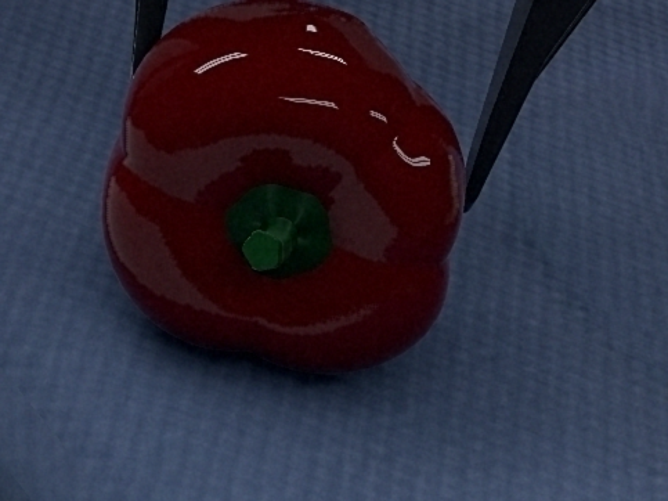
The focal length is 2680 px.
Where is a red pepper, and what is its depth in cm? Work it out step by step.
Location: (278, 121)
Edge pixels: (116, 139), (460, 224)
Span in the image = sqrt((460 - 116)**2 + (224 - 139)**2) = 354 px
Actual span ~ 7.3 cm
Depth = focal length * actual span / span in the image = 2680 * 7.3 / 354 = 55.3 cm
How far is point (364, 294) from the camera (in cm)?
55.9
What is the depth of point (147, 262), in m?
0.555
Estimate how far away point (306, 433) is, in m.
0.564
